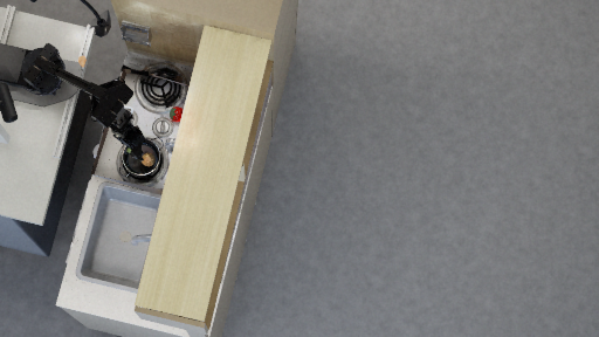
what is distance of the spot at (x=177, y=5) to the camera
Measure in m. Answer in a sentence.
Answer:
The depth of the spot at (x=177, y=5) is 3.33 metres.
Looking at this photo, what's the depth of the spot at (x=459, y=159) in m? Answer in a sentence.
Answer:
The image puts the spot at (x=459, y=159) at a depth of 4.37 metres.
Compute the depth of the spot at (x=211, y=150) in camera coordinates. Measure in m. Answer in a sentence.
Answer:
The depth of the spot at (x=211, y=150) is 3.32 metres.
distance camera the spot at (x=302, y=166)
Measure in m. Answer in a sentence.
Answer:
Relative to the camera, the spot at (x=302, y=166) sits at a depth of 4.36 metres.
Do you think the spot at (x=587, y=179) or the spot at (x=151, y=20) is closer to the camera? Answer in a sentence.
Answer:
In the comparison between the spot at (x=587, y=179) and the spot at (x=151, y=20), the closer to the camera is the spot at (x=151, y=20).
